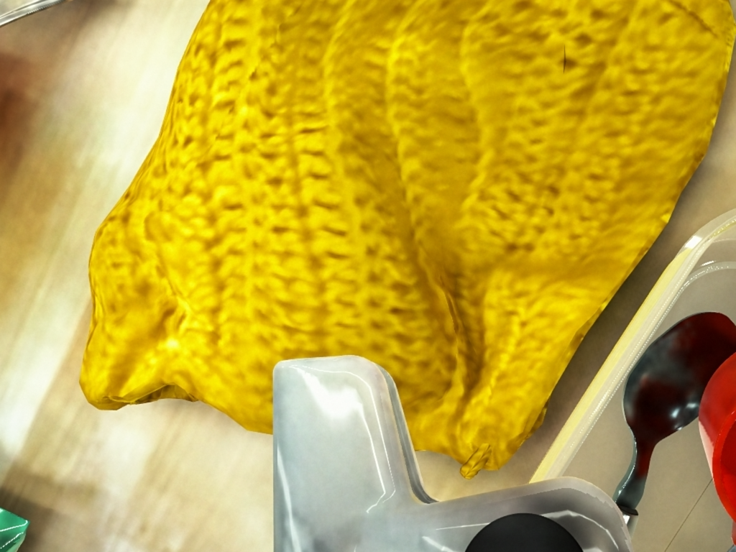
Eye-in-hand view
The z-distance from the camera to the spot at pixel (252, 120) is 20.8 centimeters.
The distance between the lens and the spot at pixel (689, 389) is 24.9 centimeters.
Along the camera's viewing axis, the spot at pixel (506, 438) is 23.2 centimeters out.
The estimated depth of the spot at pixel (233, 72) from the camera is 21.2 centimeters.
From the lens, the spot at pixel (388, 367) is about 22.3 centimeters away.
